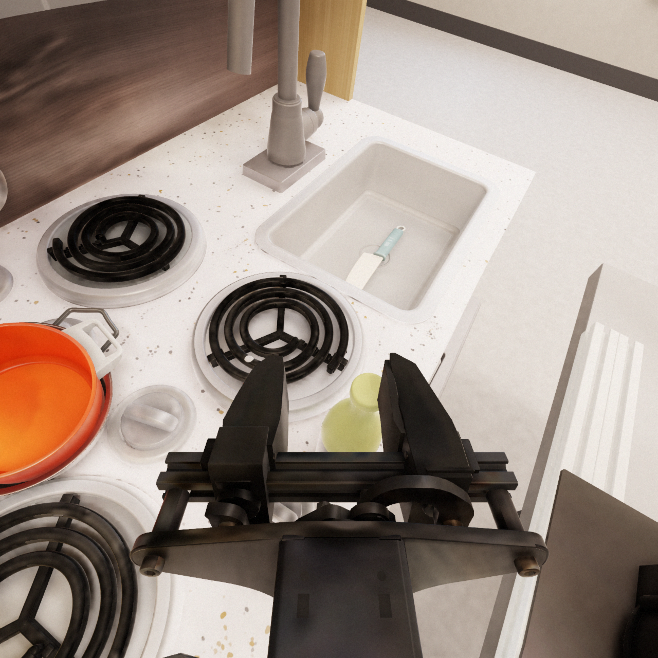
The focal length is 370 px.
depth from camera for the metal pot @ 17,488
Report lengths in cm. The depth is 19.0 centimetres.
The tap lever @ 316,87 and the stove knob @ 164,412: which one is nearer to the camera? I'd say the stove knob.
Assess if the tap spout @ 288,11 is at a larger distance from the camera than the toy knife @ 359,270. no
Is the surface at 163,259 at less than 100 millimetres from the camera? no
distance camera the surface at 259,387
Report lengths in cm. Roughly 12.0 centimetres.
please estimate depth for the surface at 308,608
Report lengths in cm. It's roughly 7.4 centimetres from the lens.
